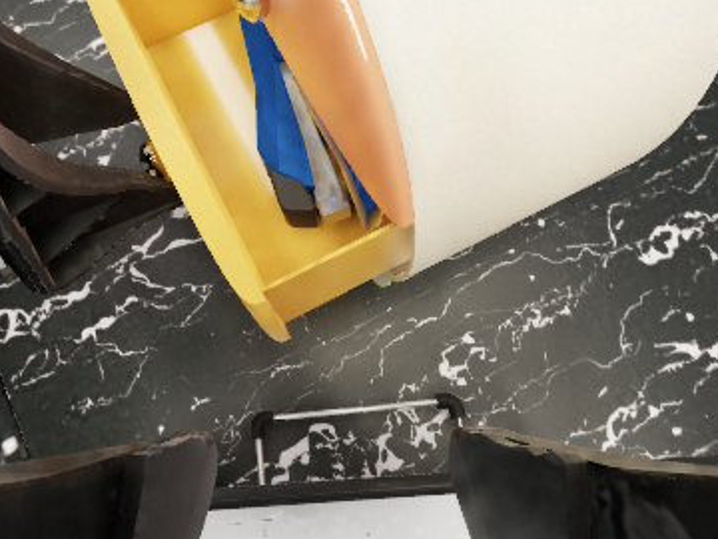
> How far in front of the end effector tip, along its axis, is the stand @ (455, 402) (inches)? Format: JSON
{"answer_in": 6.9}
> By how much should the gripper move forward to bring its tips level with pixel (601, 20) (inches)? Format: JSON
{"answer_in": 4.8}
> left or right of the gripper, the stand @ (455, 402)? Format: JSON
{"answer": "right"}
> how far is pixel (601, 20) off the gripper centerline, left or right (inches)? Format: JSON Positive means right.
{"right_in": 3.8}
